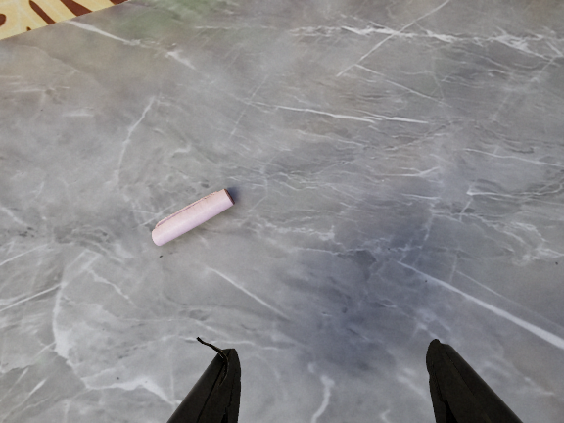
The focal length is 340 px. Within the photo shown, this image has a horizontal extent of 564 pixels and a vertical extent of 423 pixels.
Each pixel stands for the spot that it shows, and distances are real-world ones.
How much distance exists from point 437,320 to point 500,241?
0.213ft

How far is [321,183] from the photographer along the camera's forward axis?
0.798ft

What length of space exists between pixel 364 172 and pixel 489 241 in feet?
0.31

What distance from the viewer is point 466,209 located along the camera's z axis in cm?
20.9

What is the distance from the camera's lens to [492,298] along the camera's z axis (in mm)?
184

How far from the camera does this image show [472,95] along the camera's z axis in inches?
9.68

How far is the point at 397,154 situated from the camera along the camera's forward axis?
0.24m

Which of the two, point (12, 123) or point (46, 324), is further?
point (12, 123)

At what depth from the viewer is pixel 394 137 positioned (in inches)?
9.68

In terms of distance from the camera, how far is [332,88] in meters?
0.28

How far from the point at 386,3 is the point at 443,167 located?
19.0 cm

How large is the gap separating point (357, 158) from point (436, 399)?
7.14 inches

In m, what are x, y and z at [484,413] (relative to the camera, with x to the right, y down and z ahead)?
(0.040, 0.040, 0.063)

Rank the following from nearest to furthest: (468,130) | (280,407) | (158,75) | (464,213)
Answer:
(280,407) → (464,213) → (468,130) → (158,75)

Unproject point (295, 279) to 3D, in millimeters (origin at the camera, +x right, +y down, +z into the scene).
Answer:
(9, 44, 217)

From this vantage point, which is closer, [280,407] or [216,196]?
[280,407]

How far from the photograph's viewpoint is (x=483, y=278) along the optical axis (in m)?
0.19
